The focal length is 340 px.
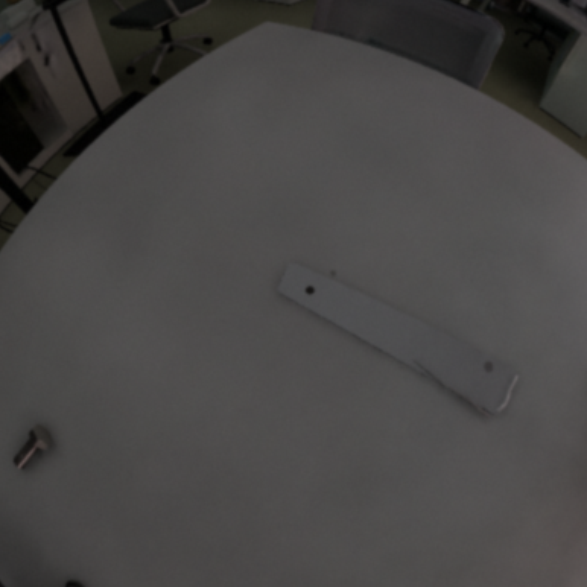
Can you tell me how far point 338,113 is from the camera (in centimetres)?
49.9

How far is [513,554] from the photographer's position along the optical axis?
0.244 metres

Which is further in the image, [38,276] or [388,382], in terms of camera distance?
[38,276]

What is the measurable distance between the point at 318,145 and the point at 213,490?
1.509 feet

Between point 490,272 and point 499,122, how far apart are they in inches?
14.30

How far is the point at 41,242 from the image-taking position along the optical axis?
0.416m

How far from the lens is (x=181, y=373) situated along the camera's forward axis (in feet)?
1.115

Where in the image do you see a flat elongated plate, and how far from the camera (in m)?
(318, 297), 0.368 m

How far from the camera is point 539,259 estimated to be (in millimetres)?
393

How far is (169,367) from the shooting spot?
34.3 cm

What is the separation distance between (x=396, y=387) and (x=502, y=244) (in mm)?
255

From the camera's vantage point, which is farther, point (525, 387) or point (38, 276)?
point (38, 276)

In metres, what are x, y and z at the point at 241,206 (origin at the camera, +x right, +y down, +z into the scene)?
(-0.067, -0.111, 0.422)

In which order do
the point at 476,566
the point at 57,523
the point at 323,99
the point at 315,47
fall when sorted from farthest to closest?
1. the point at 315,47
2. the point at 323,99
3. the point at 57,523
4. the point at 476,566

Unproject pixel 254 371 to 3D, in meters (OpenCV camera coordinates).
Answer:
(-0.040, 0.079, 0.340)

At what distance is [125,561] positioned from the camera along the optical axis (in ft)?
0.838

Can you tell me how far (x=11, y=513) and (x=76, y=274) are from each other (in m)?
0.332

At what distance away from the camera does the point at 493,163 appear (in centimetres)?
46.4
